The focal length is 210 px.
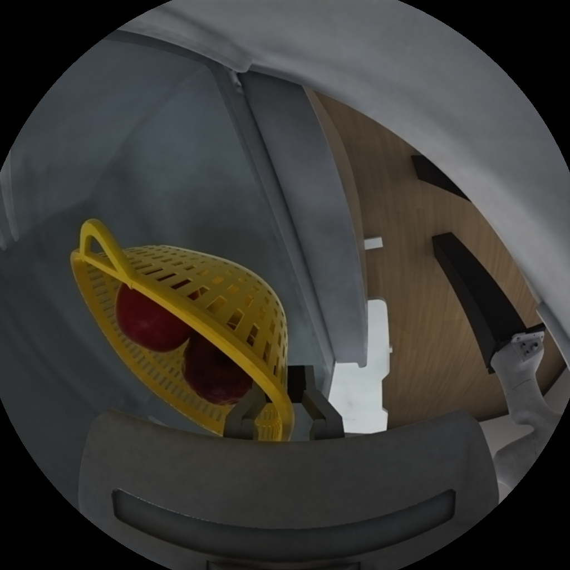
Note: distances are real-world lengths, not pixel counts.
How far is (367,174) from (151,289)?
4.071ft

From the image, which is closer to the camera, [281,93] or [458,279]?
[281,93]

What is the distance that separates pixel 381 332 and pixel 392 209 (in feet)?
2.592

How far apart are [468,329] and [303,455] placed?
6.403 ft

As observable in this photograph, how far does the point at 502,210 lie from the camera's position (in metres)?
0.084

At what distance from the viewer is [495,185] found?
0.219 feet

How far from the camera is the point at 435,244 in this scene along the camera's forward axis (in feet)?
3.303

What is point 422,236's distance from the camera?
108.0 centimetres

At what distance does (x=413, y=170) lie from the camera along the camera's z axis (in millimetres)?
897

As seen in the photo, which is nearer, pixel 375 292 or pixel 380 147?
pixel 380 147

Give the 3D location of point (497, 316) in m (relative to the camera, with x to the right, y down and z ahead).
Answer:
(0.700, 0.103, 0.436)

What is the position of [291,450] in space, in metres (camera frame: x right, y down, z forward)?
(0.003, 0.065, 0.065)

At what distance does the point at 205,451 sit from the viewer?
62 millimetres

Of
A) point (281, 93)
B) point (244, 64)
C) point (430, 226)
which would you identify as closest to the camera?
point (244, 64)

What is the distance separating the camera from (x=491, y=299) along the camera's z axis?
50.0 cm

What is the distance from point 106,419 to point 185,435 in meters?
0.047

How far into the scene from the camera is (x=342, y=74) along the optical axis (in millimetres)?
73
